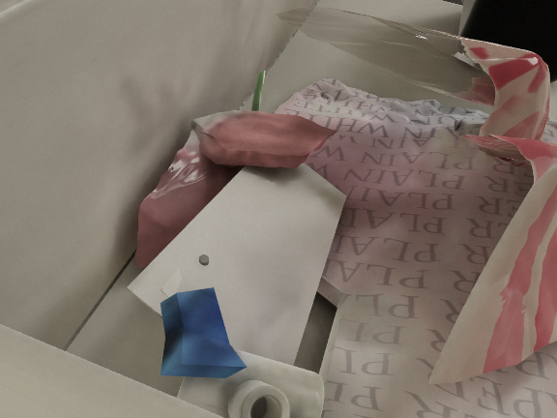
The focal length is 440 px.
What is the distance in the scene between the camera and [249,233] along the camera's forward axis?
0.216 meters

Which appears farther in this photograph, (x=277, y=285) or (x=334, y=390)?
(x=277, y=285)

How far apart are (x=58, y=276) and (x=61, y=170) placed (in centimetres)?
4.9

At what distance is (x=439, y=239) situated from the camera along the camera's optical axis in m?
0.253

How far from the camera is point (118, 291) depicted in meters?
0.236

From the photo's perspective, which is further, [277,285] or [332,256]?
[332,256]

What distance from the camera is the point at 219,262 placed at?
0.641ft

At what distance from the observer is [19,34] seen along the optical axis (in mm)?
127

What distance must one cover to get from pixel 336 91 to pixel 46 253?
0.275 m

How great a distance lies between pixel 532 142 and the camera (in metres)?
0.191

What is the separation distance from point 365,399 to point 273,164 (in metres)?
0.134

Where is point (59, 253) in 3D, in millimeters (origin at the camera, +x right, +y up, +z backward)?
(-90, -19, -182)

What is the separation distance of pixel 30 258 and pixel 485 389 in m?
0.182

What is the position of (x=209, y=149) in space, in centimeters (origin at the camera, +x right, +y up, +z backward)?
(-3.9, 3.4, -25.1)

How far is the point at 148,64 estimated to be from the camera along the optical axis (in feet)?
0.661

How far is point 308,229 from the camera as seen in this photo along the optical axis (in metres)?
0.241

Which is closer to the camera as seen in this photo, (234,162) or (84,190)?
(84,190)

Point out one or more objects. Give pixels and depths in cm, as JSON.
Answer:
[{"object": "crumpled plastic bag", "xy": [542, 249], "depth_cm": 18.5}]
